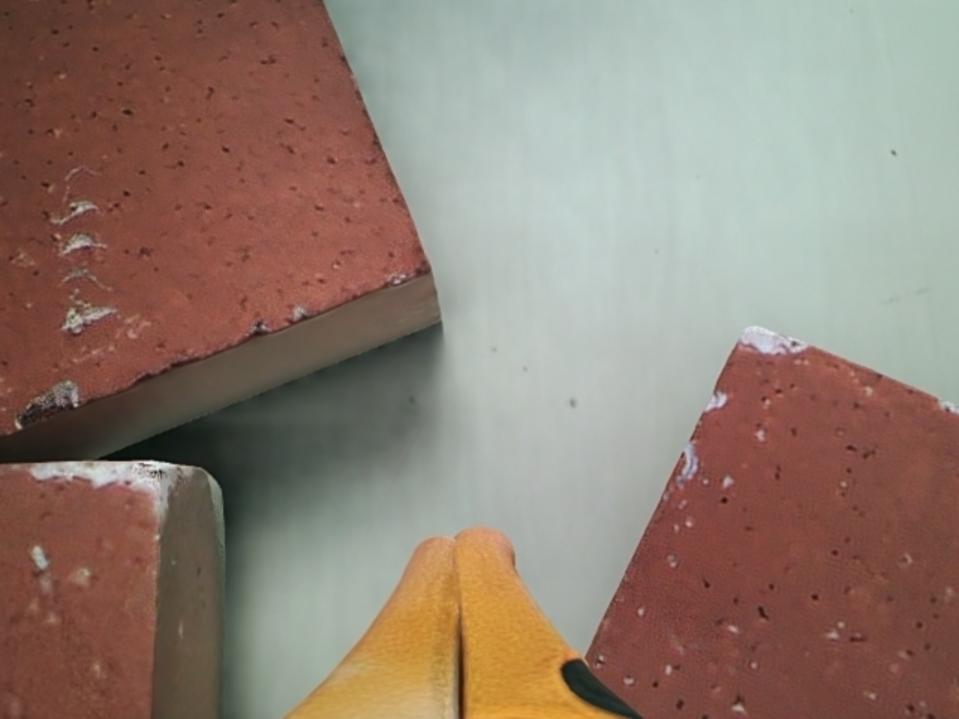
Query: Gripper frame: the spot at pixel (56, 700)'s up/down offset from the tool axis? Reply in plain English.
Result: Around 4.3 centimeters down, I think.
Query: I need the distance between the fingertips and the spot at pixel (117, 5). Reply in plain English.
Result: The fingertips are 16.0 centimeters from the spot at pixel (117, 5).
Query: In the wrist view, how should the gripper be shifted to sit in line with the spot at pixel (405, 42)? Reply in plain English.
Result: Move 1.6 centimeters left and 8.8 centimeters up.
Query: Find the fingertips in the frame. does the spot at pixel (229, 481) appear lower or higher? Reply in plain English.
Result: The spot at pixel (229, 481) is higher in the frame.
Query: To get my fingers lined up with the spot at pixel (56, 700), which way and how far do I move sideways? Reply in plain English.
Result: Around 8.1 centimeters left.
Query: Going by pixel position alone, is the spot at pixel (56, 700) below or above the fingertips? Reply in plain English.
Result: The spot at pixel (56, 700) appears below the fingertips in the camera image.
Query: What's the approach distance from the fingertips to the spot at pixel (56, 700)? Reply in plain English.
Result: I'd say 2.8 centimeters.
